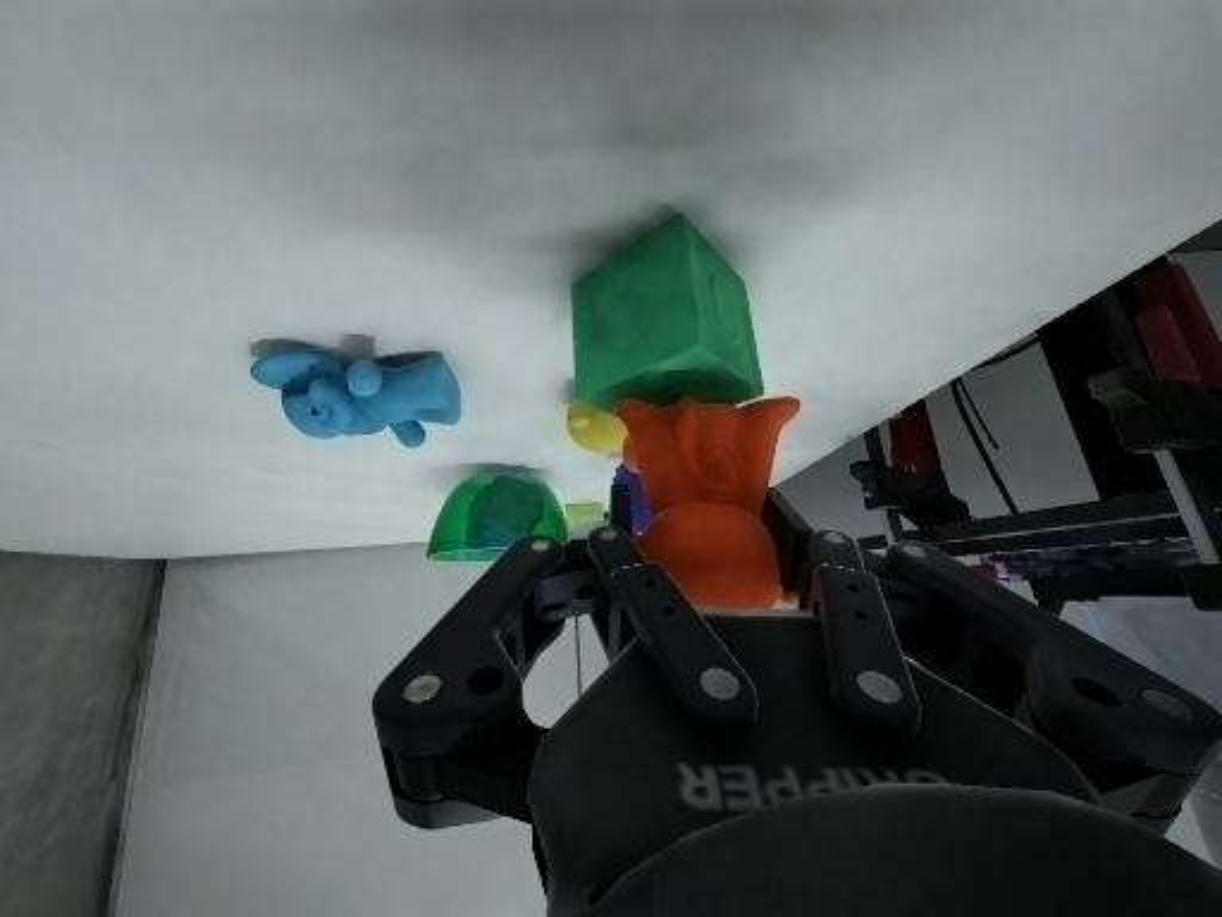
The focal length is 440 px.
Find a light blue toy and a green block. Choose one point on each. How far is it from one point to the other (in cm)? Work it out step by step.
Light blue toy: at (373, 397), depth ≈ 22.3 cm
Green block: at (667, 287), depth ≈ 14.7 cm
Offset in the image plane ≈ 14.3 cm
Depth offset = 22.3 − 14.7 = 7.6 cm
Distance = √(offset in the image plane² + depth offset²) = √(14.3² + 7.6²) = 16.2 cm
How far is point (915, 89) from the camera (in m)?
0.118
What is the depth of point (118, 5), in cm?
9.1
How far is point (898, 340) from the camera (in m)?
0.247
